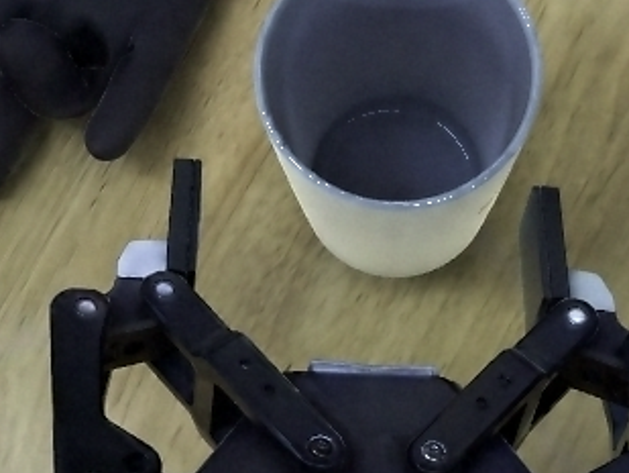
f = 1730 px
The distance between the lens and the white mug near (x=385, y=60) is 60 cm.
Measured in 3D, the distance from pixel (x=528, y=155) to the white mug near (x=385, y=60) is 7 cm.
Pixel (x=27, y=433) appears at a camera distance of 62 cm.
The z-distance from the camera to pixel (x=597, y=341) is 42 cm.
